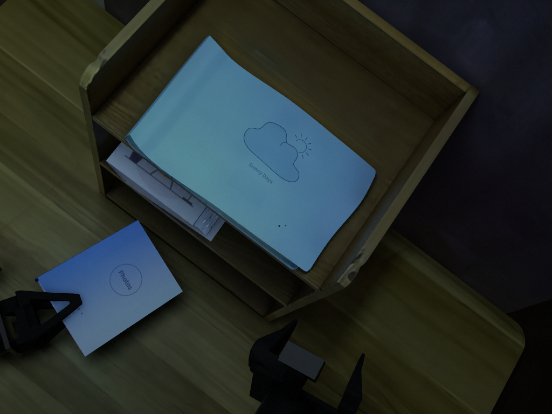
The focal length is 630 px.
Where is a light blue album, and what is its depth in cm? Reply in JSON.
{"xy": [299, 181], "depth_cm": 68.7}
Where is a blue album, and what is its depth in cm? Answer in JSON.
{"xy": [138, 283], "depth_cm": 87.1}
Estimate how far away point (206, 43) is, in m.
0.71
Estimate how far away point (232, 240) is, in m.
0.83
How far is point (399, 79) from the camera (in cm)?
73.1
